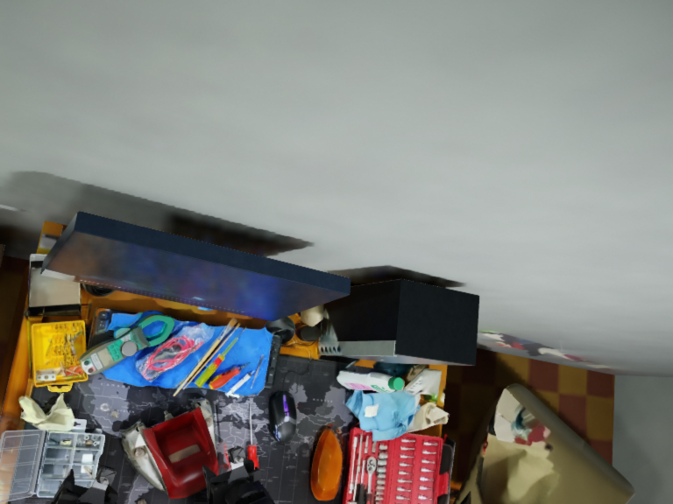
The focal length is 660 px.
The direct distance between the blue cloth seen at (x=250, y=338) and the red socket set case seen at (x=415, y=472) works out to 0.59 m.
The range from the camera to point (x=394, y=444) is 1.77 m.
The estimated depth of the desktop computer tower seen at (x=400, y=306) from the camera is 1.45 m.
Seen from the camera, of the red socket set case seen at (x=415, y=472) and the desk monitor seen at (x=233, y=282) the further one is the red socket set case.
Between the blue cloth seen at (x=250, y=338) and point (x=237, y=474), the one lying at greater depth is the blue cloth seen at (x=250, y=338).
Seen from the camera, point (x=87, y=431) lies at a depth of 1.40 m.
Point (x=151, y=334) sits 1.45 m from the camera.
